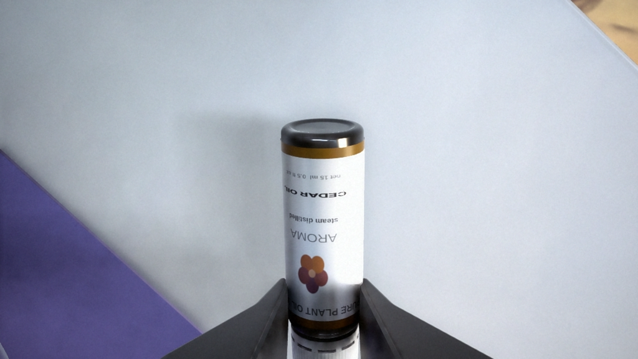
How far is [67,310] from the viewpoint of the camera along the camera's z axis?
21.7cm

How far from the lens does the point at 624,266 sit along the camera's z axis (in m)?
0.21

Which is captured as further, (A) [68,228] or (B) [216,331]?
(A) [68,228]

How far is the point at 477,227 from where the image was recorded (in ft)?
0.68

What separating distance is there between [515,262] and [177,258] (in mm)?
130

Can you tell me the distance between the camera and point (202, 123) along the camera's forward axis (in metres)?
0.20

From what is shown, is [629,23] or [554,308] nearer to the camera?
[554,308]

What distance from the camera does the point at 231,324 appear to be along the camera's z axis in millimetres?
130

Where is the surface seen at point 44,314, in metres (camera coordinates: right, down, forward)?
(-0.108, 0.053, 0.217)

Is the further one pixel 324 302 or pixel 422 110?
pixel 422 110

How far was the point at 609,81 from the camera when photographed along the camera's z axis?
7.55 inches

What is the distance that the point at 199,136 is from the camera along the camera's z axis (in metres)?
0.20

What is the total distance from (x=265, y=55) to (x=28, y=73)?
0.08 metres

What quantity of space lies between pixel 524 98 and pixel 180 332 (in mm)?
158

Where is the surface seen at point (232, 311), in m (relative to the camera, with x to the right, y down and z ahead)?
(-0.035, 0.052, 0.219)

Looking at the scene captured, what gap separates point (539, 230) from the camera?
0.682 ft

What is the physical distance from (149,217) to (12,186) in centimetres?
5.0
